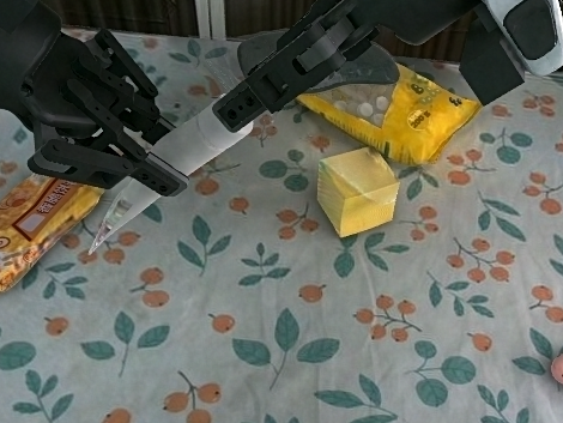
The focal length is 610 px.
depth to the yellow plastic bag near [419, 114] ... 79.1 centimeters.
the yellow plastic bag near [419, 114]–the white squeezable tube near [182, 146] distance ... 43.4 centimeters.
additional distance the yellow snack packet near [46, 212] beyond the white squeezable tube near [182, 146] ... 26.2 centimeters.
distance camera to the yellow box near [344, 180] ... 67.5 centimeters.
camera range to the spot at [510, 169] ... 78.4 centimeters.
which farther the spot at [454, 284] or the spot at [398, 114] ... The spot at [398, 114].
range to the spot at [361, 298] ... 65.3 centimeters.
